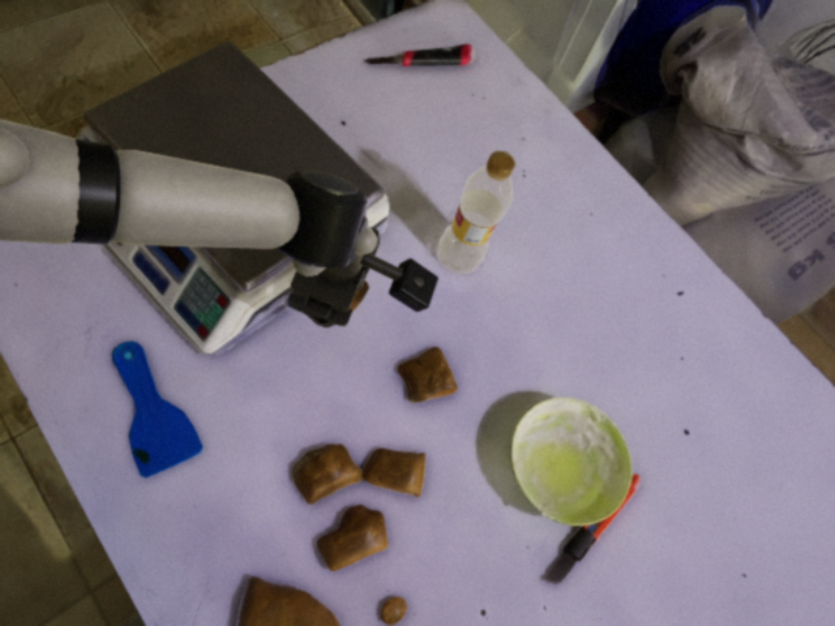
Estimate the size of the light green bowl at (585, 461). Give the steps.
Real size ≈ 16.0 cm
Opposite edges: (571, 398), (571, 525)
Size in the image = 525 − 398 = 127 px
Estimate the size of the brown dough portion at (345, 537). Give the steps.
Real size ≈ 8.4 cm
Opposite edges: (318, 549), (384, 520)
Size in the image = √((384 − 318)² + (549 − 520)²) = 72 px
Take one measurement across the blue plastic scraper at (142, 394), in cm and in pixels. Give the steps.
Real size ≈ 17.5 cm
Opposite edges: (121, 343), (174, 466)
Size in the image = √((174 − 121)² + (466 − 343)²) = 134 px
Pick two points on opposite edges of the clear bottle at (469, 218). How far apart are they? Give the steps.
Real size ≈ 5.8 cm
Opposite edges: (455, 212), (494, 230)
Size in the image = √((494 − 455)² + (230 − 212)²) = 43 px
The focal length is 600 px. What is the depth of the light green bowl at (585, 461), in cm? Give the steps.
Depth = focal length × real size ÷ size in the image = 600 × 16.0 ÷ 127 = 75.6 cm
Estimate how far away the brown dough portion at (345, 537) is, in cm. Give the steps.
Depth = focal length × real size ÷ size in the image = 600 × 8.4 ÷ 72 = 70.0 cm
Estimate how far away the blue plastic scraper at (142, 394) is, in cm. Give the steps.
Depth = focal length × real size ÷ size in the image = 600 × 17.5 ÷ 134 = 78.4 cm
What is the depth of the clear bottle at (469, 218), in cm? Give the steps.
Depth = focal length × real size ÷ size in the image = 600 × 5.8 ÷ 43 = 80.9 cm
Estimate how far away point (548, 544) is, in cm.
76.5
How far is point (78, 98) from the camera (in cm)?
204.8
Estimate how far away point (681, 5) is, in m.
1.667
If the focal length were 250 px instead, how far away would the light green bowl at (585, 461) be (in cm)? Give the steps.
Depth = focal length × real size ÷ size in the image = 250 × 16.0 ÷ 127 = 31.5 cm
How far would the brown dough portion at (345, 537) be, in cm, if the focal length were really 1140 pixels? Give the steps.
Depth = focal length × real size ÷ size in the image = 1140 × 8.4 ÷ 72 = 133.0 cm
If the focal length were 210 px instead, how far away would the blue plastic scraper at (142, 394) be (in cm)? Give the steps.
Depth = focal length × real size ÷ size in the image = 210 × 17.5 ÷ 134 = 27.4 cm
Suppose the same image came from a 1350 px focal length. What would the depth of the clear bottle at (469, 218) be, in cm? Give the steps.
Depth = focal length × real size ÷ size in the image = 1350 × 5.8 ÷ 43 = 182.1 cm
